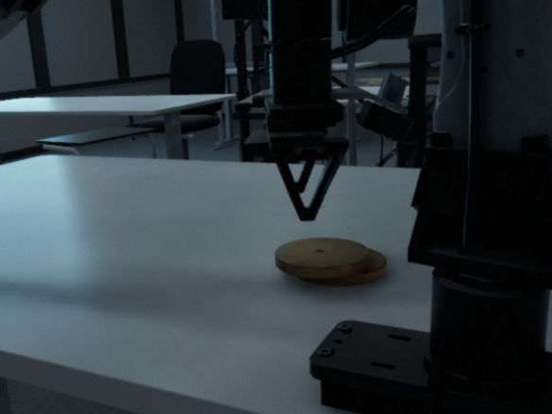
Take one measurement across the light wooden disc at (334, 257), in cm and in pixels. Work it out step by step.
True size: about 8.7 cm
Opposite edges: (275, 257), (368, 257)
Size in pixels = 368 - 275 = 93 px
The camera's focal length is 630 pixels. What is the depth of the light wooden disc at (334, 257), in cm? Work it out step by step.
Depth = focal length * true size / size in pixels = 630 * 8.7 / 93 = 58.9 cm
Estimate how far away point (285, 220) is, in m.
0.81
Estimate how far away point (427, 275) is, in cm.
59.8
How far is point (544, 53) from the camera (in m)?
0.30
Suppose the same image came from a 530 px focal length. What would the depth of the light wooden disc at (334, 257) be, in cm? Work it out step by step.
Depth = focal length * true size / size in pixels = 530 * 8.7 / 93 = 49.6 cm
